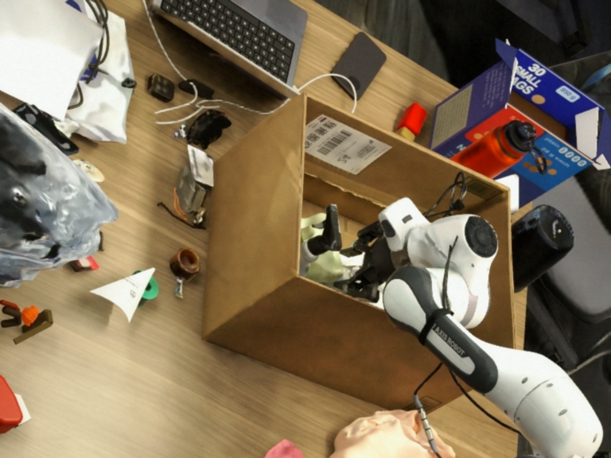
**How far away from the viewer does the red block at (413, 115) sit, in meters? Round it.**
4.1

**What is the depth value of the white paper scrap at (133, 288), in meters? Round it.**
3.5

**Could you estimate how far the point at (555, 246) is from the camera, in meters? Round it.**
4.0

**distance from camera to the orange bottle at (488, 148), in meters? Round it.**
4.0

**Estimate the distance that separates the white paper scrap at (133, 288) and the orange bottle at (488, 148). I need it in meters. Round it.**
0.8

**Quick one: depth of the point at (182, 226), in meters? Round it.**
3.7

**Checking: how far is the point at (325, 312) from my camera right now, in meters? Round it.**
3.5

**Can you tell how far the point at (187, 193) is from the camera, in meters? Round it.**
3.7

